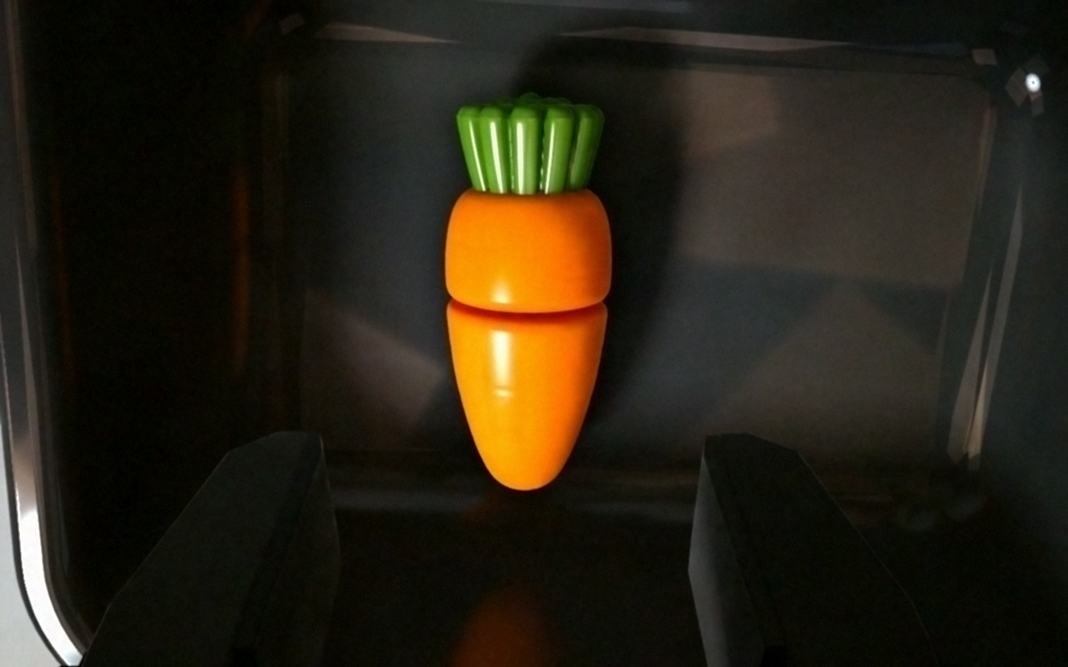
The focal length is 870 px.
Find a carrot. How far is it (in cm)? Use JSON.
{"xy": [519, 167], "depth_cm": 17.6}
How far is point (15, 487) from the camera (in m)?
0.159
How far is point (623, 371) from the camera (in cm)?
22.2
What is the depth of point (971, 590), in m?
0.209
